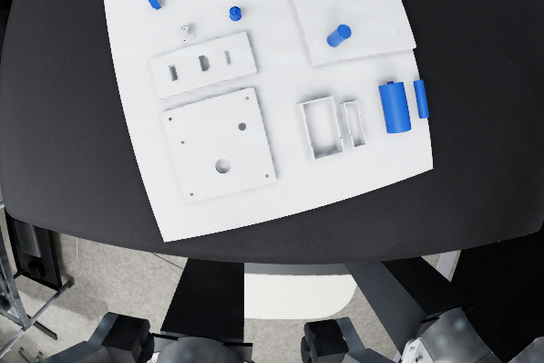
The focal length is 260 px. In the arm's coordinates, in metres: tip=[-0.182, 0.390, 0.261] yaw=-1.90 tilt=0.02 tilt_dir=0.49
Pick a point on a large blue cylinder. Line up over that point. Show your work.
Large blue cylinder: at (393, 107)
Going straight down, the gripper lands at: (239, 179)
Error right in the picture ≈ 0.176 m
Error up in the picture ≈ 0.087 m
Picture right, in the arm's axes = (cos(yaw), sin(yaw)) = (cos(-1.90), sin(-1.90)) = (-0.323, -0.946)
Picture up, in the arm's axes = (-sin(yaw), cos(yaw)) = (0.946, -0.323)
Move = error right × picture right + error up × picture up = 0.176 × (-0.323, -0.946) + 0.087 × (0.946, -0.323) = (0.025, -0.195) m
Target = tip + move = (-0.182, 0.390) + (0.025, -0.195) = (-0.157, 0.195) m
Distance to move = √(0.025² + (-0.195)²) = 0.197 m
Already lined up (within 0.02 m)? 0.197 ≥ 0.02, so no
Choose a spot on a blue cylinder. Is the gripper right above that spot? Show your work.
Blue cylinder: at (418, 86)
Going straight down, the gripper lands at: (239, 179)
Error right in the picture ≈ 0.228 m
Error up in the picture ≈ 0.118 m
Picture right, in the arm's axes = (cos(yaw), sin(yaw)) = (cos(-1.90), sin(-1.90)) = (-0.323, -0.946)
Picture up, in the arm's axes = (-sin(yaw), cos(yaw)) = (0.946, -0.323)
Move = error right × picture right + error up × picture up = 0.228 × (-0.323, -0.946) + 0.118 × (0.946, -0.323) = (0.038, -0.254) m
Target = tip + move = (-0.182, 0.390) + (0.038, -0.254) = (-0.144, 0.136) m
Distance to move = √(0.038² + (-0.254)²) = 0.257 m
Lined up (within 0.02 m)? 0.257 ≥ 0.02, so no
